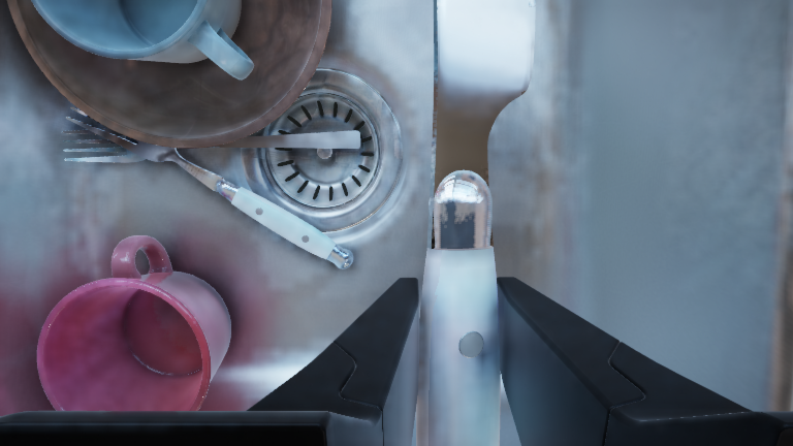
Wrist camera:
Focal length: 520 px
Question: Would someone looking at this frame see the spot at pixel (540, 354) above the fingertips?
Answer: No

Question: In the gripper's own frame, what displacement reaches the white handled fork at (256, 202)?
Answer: Left 10.9 centimetres, then down 5.9 centimetres, then forward 22.5 centimetres

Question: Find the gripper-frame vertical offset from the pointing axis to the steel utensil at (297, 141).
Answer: Down 2.6 centimetres

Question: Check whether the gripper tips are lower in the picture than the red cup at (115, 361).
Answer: No

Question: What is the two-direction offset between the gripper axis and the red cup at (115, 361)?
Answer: Left 20.5 centimetres, then down 16.0 centimetres

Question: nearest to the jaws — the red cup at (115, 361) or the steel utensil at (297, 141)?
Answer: The steel utensil

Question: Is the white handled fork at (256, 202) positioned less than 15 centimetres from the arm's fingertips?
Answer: No

